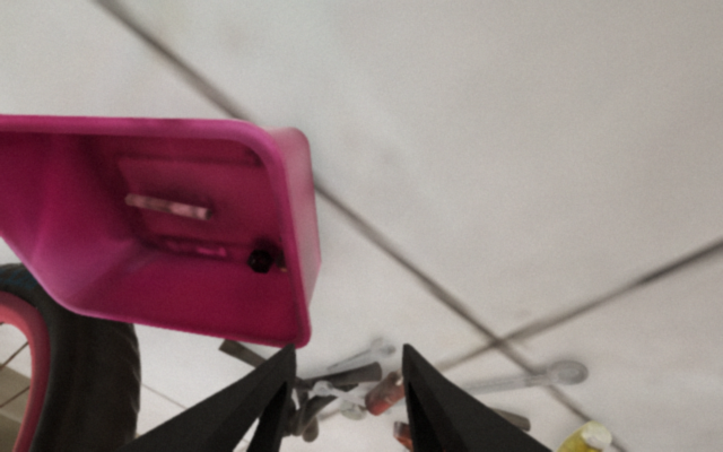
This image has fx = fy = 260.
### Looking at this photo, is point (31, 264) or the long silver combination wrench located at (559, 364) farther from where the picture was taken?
The long silver combination wrench located at (559, 364).

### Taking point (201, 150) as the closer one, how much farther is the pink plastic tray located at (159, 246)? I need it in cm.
5.3 centimetres.

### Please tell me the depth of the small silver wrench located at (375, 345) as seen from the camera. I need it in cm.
23.0 centimetres.

